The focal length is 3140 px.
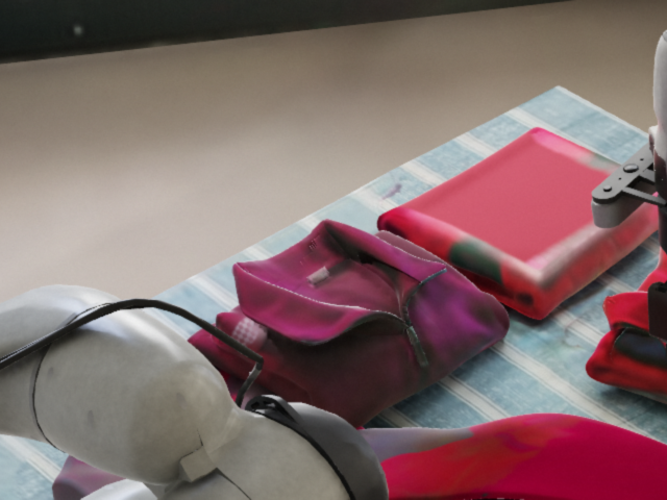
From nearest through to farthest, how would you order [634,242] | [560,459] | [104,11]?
[560,459]
[634,242]
[104,11]

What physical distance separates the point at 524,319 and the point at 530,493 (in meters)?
0.321

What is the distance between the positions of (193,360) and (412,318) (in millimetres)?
1066

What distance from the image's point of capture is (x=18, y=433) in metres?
2.159

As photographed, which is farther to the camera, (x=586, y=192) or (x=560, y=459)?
(x=586, y=192)

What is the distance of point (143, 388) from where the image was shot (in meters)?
2.054

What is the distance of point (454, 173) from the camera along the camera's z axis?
11.351 feet

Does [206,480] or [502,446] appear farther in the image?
[502,446]

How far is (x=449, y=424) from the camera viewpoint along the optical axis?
309.9 cm

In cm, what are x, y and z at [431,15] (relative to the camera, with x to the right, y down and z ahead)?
(14.3, -34.1, 456.2)

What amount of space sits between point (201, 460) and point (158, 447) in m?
0.032

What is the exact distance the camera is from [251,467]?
207.3 cm

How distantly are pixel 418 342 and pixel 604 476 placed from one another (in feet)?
0.806

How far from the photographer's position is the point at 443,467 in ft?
9.747

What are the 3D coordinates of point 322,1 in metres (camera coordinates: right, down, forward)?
(-0.016, -0.358, 4.529)

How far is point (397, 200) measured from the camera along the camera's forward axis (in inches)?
134.83

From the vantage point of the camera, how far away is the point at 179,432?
2058mm
